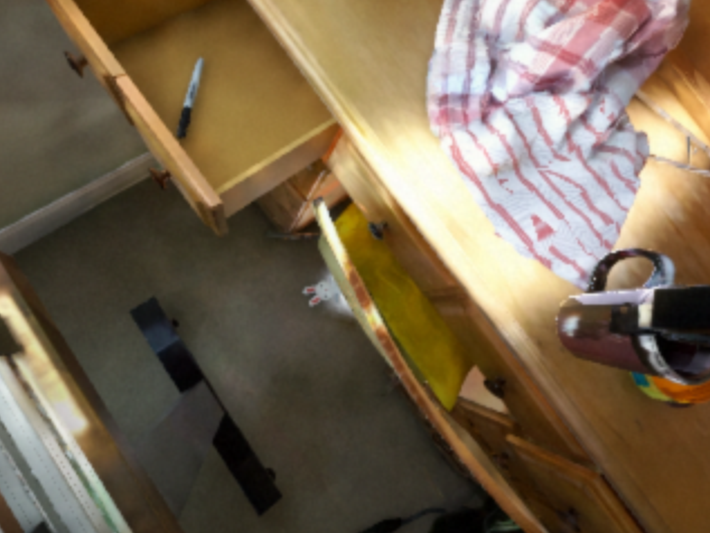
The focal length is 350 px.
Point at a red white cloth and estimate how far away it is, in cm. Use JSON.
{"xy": [576, 182], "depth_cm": 41.8}
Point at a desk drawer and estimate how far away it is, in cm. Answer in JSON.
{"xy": [171, 3], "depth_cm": 51.9}
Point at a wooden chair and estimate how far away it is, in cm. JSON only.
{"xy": [399, 359], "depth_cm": 30.2}
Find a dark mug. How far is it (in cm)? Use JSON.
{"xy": [594, 310], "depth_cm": 29.6}
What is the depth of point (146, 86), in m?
0.514
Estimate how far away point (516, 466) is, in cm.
63.6
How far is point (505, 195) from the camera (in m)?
0.409
